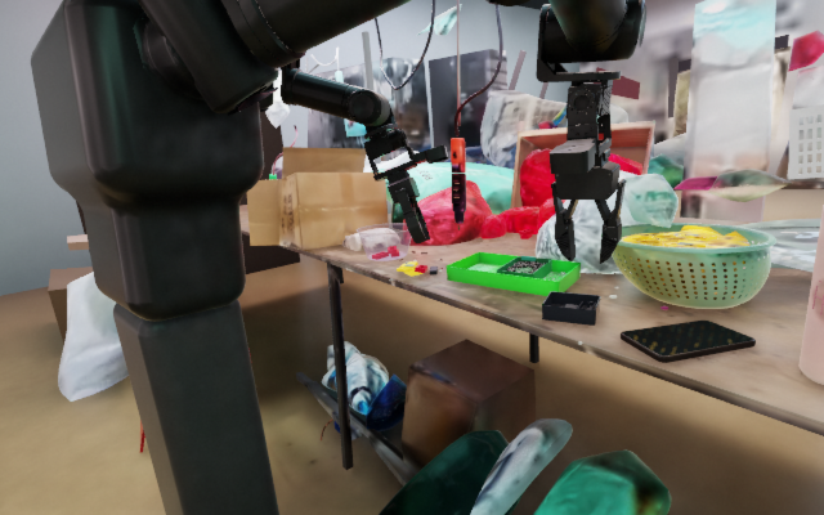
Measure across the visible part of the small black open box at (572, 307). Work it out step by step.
Actual size ≈ 8.9 cm
Edges: (542, 304), (599, 310)
Apparent size = sqrt((599 - 542)^2 + (310 - 304)^2) = 57 px
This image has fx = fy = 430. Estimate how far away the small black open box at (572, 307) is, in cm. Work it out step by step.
Distance = focal length * actual size / apparent size = 430 * 8.9 / 57 = 67.1 cm
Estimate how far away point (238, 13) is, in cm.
38.7
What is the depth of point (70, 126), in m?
0.489
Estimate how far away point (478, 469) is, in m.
1.048
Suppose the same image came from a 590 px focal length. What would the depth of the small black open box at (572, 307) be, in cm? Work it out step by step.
Distance = focal length * actual size / apparent size = 590 * 8.9 / 57 = 92.1 cm
